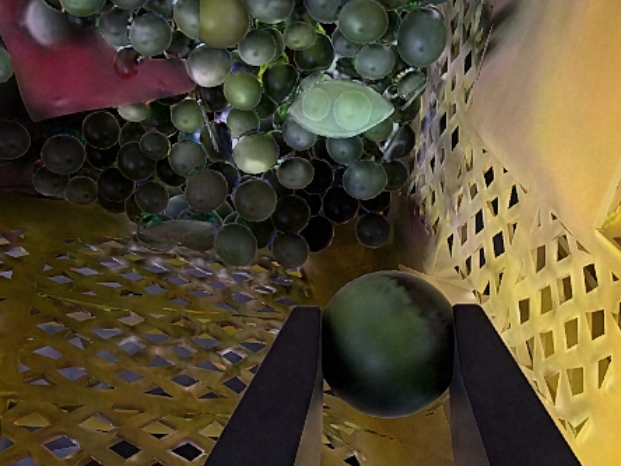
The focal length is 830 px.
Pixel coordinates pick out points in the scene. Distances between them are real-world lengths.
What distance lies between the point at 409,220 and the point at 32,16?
0.208 m

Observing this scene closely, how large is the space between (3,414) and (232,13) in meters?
0.199

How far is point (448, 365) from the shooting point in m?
0.114

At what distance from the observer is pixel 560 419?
0.946 feet

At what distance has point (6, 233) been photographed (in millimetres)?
416

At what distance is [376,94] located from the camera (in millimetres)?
392

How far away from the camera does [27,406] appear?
30.0 cm

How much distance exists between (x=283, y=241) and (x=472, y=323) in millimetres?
308

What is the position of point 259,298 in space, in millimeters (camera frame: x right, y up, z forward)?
(-25, -32, 409)

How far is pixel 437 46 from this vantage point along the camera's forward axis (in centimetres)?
38.1

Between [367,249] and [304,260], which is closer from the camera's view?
[304,260]

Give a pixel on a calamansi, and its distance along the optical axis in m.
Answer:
[213, 60], 0.396 m

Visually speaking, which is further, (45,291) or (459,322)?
(45,291)

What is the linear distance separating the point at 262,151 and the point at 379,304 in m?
0.295

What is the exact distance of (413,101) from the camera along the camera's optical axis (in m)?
0.407

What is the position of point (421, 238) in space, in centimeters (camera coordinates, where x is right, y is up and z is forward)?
(5.6, -0.3, 41.3)

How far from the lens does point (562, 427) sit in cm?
27.5

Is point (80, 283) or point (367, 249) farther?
point (367, 249)
